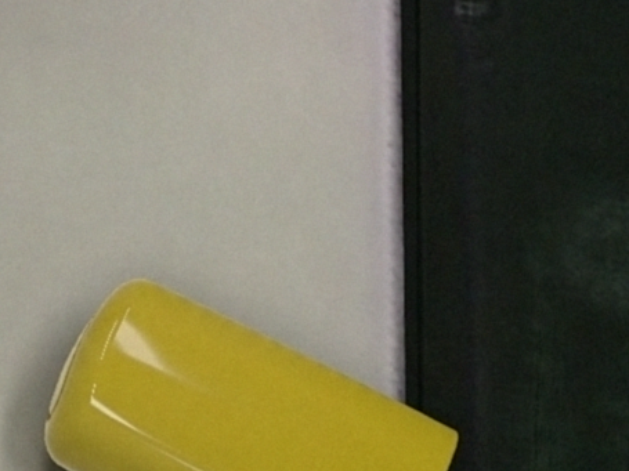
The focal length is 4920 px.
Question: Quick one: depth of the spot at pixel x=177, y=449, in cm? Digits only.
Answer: 51.4

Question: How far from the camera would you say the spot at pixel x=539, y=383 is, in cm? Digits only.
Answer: 55.6

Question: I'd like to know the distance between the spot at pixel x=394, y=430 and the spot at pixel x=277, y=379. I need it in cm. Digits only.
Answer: 1.4

